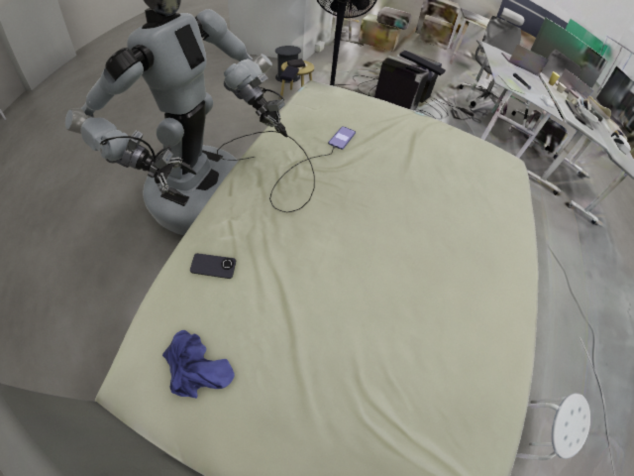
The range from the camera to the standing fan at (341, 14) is 159.7 centimeters.
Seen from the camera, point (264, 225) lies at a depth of 106.8 centimeters.
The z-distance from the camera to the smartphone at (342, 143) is 132.2 centimeters.
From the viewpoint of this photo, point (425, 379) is 81.1 centimeters away.
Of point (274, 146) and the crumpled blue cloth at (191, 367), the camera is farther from point (274, 146).
